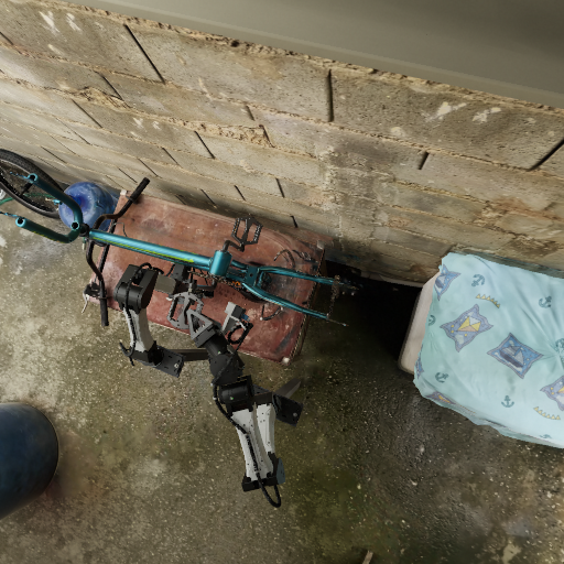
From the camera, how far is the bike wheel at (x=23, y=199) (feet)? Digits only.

8.9

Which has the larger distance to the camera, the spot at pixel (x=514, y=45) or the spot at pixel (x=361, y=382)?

spot at pixel (x=361, y=382)

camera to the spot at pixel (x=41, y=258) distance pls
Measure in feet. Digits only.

9.0

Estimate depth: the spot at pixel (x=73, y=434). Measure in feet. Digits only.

8.3

